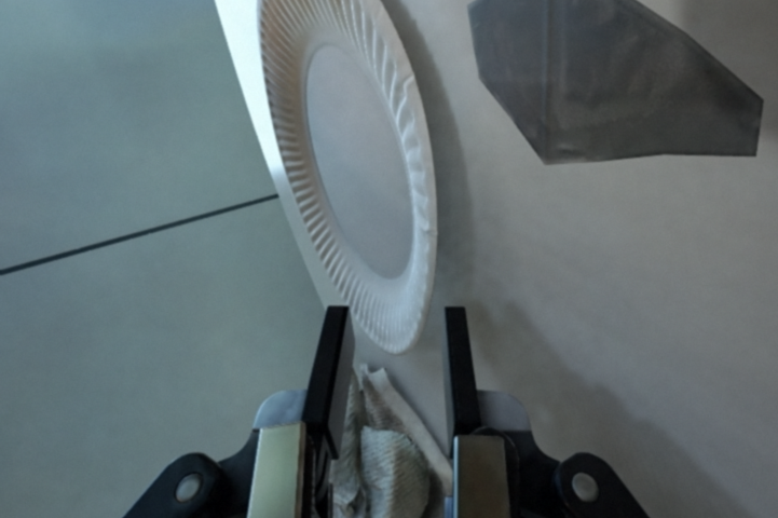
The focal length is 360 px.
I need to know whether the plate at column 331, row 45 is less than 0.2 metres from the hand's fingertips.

Yep

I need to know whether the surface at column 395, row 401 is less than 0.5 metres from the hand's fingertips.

Yep

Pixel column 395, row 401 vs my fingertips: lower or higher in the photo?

Lower

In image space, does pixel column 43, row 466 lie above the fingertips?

Nope

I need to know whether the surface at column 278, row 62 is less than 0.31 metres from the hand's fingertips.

Yep

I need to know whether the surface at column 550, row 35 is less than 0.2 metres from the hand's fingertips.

Yep

